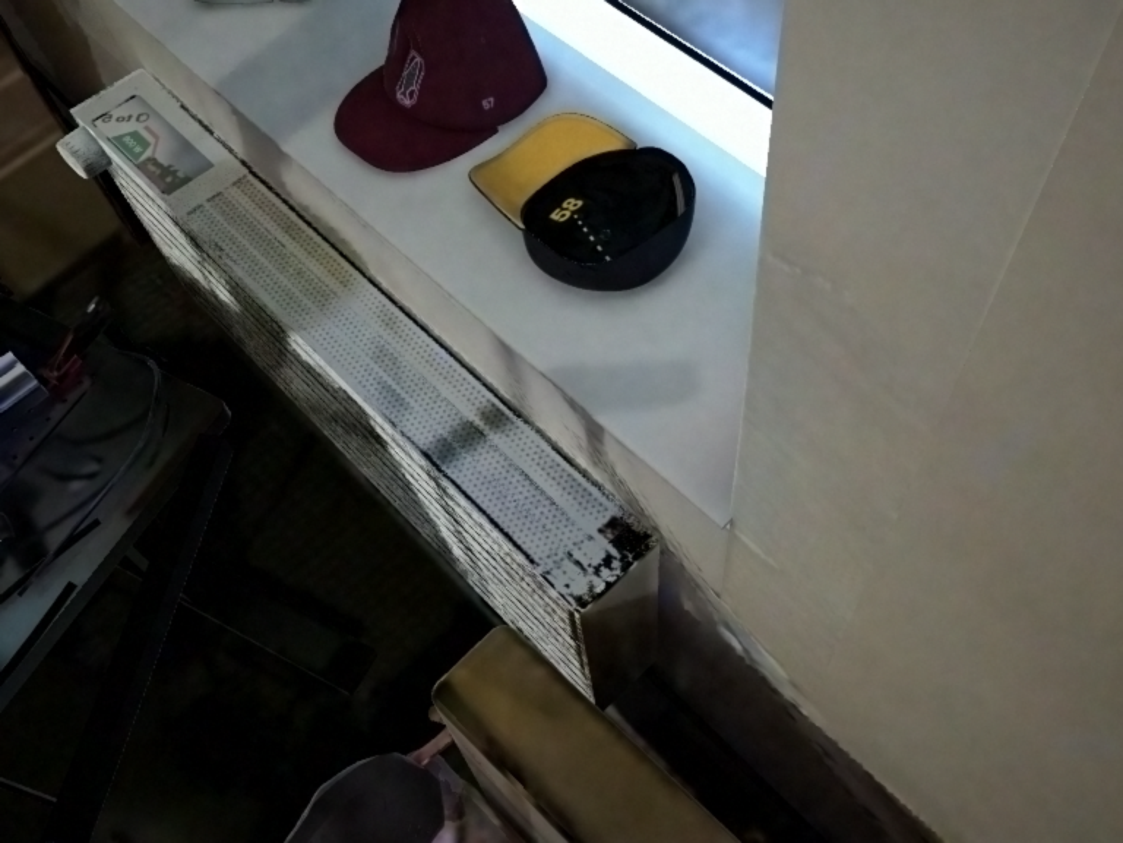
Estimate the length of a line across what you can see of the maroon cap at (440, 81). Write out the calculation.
Physical size ≈ 16.6 cm
Edges: (387, 50), (508, 122)
Size in the image = √((508 - 387)² + (122 - 50)²) = 141 px
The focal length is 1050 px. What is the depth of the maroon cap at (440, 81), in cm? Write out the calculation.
Distance = focal length × physical size / size in the image = 1050 × 16.6 / 141 = 123.6 cm
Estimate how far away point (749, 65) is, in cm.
113.2
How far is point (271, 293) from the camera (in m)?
1.33
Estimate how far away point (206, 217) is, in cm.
140.1
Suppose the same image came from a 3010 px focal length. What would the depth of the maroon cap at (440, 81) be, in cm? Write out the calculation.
Distance = focal length × physical size / size in the image = 3010 × 16.6 / 141 = 354.4 cm
